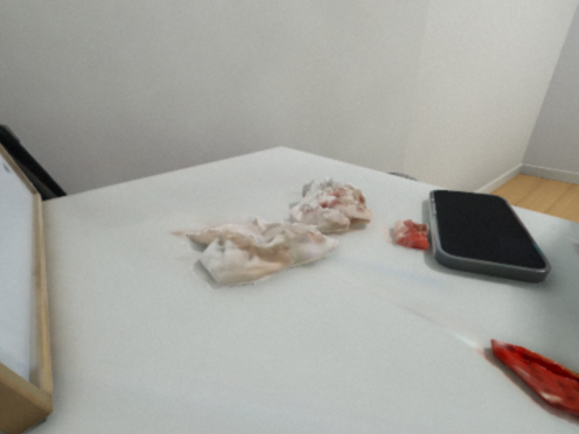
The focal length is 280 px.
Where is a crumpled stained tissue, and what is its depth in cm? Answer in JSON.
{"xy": [327, 197], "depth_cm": 29.7}
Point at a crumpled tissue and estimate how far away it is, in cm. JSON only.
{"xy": [260, 244], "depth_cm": 23.4}
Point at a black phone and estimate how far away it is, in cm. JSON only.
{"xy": [459, 222], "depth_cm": 27.1}
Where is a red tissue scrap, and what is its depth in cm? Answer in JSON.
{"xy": [530, 366], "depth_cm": 14.5}
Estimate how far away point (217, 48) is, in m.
0.647
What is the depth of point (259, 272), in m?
0.217
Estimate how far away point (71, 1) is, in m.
0.478
